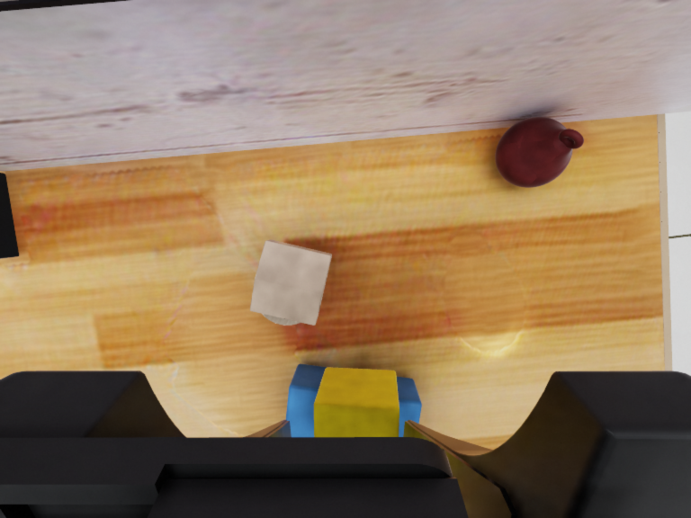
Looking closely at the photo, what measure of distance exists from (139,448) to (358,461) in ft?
0.074

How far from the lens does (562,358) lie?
19.3 cm

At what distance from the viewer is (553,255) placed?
187mm

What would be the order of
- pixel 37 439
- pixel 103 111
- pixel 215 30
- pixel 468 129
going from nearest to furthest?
pixel 37 439 < pixel 215 30 < pixel 103 111 < pixel 468 129

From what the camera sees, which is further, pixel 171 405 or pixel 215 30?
pixel 171 405

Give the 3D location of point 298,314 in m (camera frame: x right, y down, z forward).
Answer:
(-0.020, 0.024, 0.149)

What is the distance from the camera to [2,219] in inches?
7.01

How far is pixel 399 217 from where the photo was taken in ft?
0.606

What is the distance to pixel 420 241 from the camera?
0.186 m

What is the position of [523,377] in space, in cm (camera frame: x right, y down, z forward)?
(9.9, 6.6, 19.4)

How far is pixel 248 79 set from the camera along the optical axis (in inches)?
3.79

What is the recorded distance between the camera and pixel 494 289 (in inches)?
7.44

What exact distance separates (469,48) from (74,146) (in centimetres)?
15.7

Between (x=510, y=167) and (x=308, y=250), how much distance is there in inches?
3.93

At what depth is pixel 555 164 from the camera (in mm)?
149

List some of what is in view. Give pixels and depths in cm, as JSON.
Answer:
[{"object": "dark red rounded bulb", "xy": [538, 156], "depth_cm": 14.8}, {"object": "beige block", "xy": [299, 274], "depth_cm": 14.7}]

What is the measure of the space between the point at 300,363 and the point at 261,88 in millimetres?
141

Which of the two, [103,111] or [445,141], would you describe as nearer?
[103,111]
